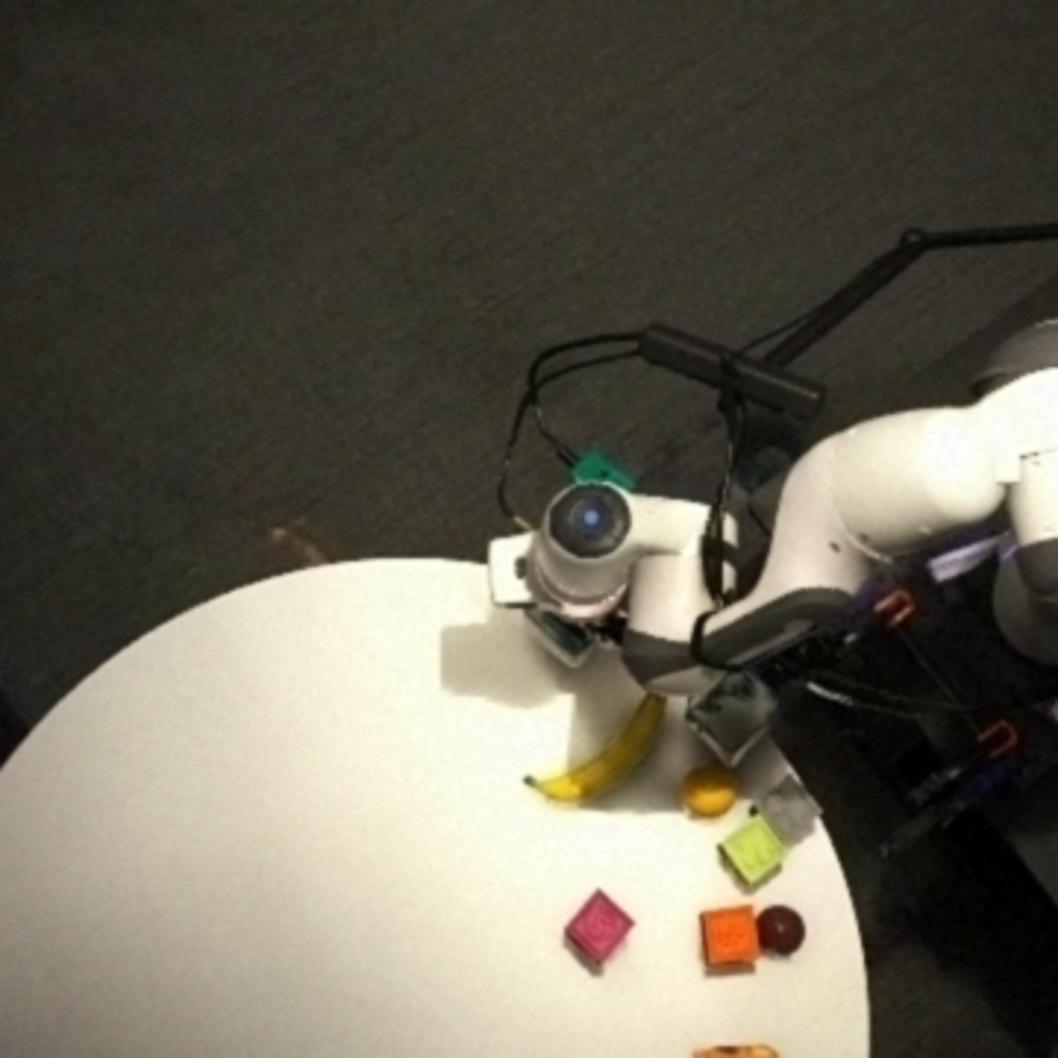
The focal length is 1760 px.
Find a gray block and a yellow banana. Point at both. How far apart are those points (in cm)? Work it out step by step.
Gray block: pixel (792, 815), depth ≈ 187.9 cm
Yellow banana: pixel (648, 715), depth ≈ 191.7 cm
Gap across the image ≈ 18.6 cm
Depth gap = 191.7 - 187.9 = 3.8 cm
Straight-line distance = √(gap across the image² + depth gap²) = √(18.6² + 3.8²) = 19.0 cm
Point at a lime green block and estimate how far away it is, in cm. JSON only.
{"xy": [750, 847], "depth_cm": 186.8}
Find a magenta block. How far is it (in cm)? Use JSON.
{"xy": [601, 930], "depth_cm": 183.4}
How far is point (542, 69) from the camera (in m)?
3.001
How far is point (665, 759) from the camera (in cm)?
193.8
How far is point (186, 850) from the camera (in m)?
1.871
